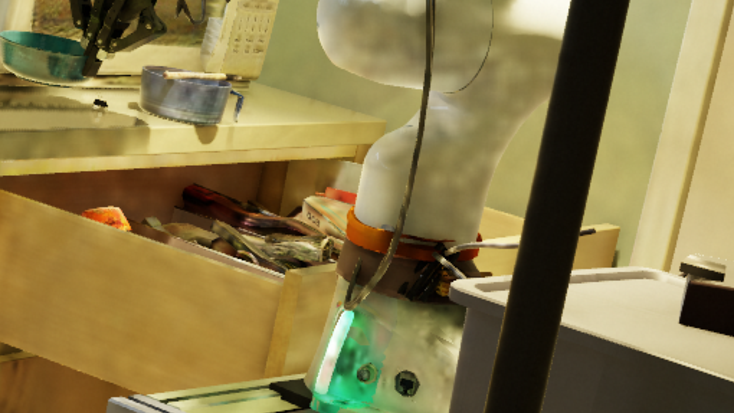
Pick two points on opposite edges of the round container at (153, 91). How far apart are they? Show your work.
Physical size ≈ 12.6 cm
Edge pixels: (139, 87), (241, 108)
Apparent size = sqrt((241 - 139)^2 + (108 - 87)^2) = 104 px
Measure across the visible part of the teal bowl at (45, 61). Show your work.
Physical size ≈ 9.4 cm
Edge pixels: (0, 53), (84, 65)
Apparent size = sqrt((84 - 0)^2 + (65 - 53)^2) = 85 px
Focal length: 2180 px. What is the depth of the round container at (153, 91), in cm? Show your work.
Distance = focal length * physical size / apparent size = 2180 * 12.6 / 104 = 264.1 cm
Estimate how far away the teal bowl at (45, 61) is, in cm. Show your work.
Distance = focal length * physical size / apparent size = 2180 * 9.4 / 85 = 241.1 cm
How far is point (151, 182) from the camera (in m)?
2.766
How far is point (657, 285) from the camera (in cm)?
190.3
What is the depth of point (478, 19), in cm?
182.3
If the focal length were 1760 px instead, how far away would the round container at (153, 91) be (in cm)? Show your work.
Distance = focal length * physical size / apparent size = 1760 * 12.6 / 104 = 213.2 cm
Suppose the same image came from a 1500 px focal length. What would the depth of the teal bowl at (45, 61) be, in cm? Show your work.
Distance = focal length * physical size / apparent size = 1500 * 9.4 / 85 = 165.9 cm
